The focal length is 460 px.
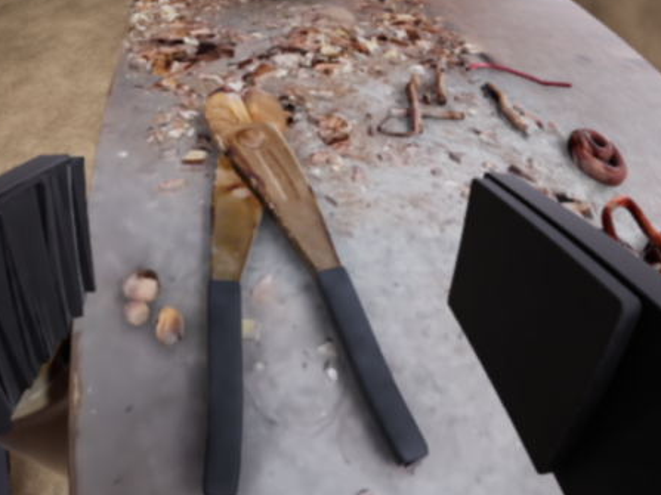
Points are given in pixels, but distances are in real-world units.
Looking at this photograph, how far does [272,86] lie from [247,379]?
0.185 meters

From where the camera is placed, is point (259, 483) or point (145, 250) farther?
point (145, 250)

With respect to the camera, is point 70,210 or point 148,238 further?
point 148,238

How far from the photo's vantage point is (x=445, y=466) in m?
0.143

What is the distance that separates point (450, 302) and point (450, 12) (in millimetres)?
392

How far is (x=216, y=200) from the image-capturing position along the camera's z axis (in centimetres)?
19.3

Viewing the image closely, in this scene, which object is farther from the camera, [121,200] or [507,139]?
[507,139]

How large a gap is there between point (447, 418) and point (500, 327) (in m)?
0.101

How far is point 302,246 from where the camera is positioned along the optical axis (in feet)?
0.589

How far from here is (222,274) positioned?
0.168m

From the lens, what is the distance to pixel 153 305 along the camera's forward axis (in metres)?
0.167

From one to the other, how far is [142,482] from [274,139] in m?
0.160

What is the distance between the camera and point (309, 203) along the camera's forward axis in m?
0.193

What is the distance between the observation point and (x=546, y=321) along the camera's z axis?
0.055 meters

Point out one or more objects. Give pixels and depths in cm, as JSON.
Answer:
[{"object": "pliers", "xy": [253, 136], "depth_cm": 20.8}, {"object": "reddish-brown coil", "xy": [583, 148], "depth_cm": 25.1}]

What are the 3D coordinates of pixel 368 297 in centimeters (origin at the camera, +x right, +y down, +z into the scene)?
(1.6, 2.0, 18.3)

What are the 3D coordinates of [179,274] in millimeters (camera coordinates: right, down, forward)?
(-61, 11, 177)

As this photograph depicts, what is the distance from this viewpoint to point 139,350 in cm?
15.4
